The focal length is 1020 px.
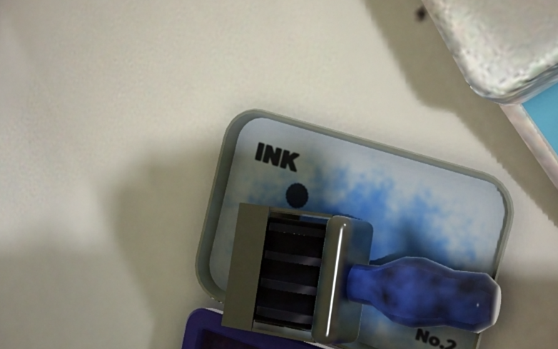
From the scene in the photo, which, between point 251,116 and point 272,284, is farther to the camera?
point 251,116

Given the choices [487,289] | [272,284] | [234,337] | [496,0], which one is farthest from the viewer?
[234,337]

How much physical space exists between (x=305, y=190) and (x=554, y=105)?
0.391 feet

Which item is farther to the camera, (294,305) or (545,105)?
(294,305)

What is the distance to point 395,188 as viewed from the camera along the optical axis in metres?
0.33

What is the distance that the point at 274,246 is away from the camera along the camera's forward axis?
32.7cm

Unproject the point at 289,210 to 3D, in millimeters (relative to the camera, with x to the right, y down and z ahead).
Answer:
(3, 11, 323)

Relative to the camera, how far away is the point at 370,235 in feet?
1.08

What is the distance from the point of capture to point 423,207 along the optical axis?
0.33m

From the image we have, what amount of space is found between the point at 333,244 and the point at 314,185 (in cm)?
3.7

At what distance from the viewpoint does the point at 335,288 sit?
31.2 centimetres

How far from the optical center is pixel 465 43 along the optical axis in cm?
23.5

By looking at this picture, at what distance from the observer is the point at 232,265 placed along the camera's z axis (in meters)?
0.33

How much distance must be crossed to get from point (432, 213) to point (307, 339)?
0.06 m

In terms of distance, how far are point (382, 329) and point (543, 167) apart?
3.80 inches

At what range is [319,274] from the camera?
0.32 metres

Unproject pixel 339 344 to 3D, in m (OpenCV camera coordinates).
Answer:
(0.020, 0.056, 0.335)
